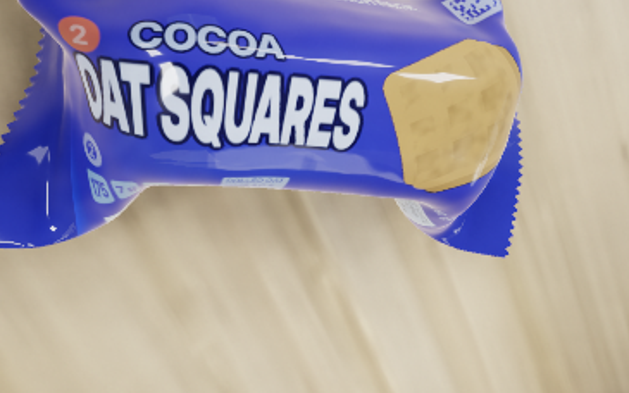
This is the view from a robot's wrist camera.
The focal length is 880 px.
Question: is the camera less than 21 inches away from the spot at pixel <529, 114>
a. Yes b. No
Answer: a

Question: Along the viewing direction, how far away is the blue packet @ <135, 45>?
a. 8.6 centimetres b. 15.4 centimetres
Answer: b

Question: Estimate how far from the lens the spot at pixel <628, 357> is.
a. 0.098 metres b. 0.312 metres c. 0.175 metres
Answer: b

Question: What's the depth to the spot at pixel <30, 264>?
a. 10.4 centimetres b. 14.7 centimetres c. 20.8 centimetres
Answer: c

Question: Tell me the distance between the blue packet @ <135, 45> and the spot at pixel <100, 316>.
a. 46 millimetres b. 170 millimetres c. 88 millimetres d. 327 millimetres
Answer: c

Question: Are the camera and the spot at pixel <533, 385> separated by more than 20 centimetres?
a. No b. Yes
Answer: b

